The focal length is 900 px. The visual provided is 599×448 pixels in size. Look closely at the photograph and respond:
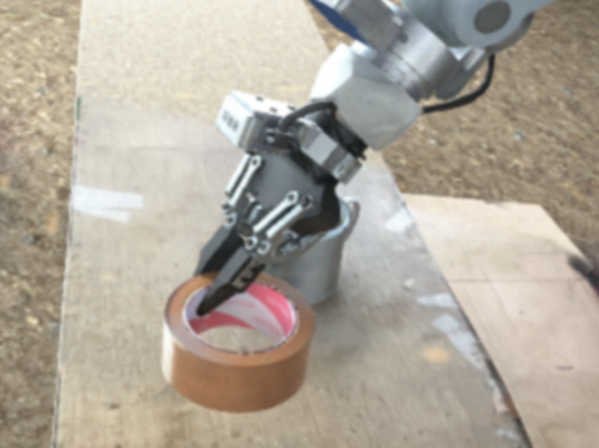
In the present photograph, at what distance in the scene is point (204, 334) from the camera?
0.77m

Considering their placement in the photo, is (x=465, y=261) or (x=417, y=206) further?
(x=417, y=206)

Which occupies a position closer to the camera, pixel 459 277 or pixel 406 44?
pixel 406 44

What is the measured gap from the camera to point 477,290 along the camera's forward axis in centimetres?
132.8

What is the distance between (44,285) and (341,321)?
57.4 centimetres

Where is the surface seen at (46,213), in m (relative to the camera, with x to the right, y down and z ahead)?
(-0.383, -0.015, 1.368)

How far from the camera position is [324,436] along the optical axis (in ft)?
2.26

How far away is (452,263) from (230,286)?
795mm

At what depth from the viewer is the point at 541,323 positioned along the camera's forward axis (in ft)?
4.19

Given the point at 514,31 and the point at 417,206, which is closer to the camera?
the point at 514,31

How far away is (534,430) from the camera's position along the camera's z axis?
109.9 cm

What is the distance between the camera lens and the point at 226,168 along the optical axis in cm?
101.0

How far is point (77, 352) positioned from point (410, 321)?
0.29 m

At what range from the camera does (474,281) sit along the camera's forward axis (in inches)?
53.02

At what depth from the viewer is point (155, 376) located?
2.370ft

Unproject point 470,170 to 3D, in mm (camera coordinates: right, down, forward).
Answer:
(317, -99, 1653)

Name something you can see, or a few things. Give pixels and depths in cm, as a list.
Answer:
- orange-brown tape roll (279, 312): 65.0 cm

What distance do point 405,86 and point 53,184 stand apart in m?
0.95
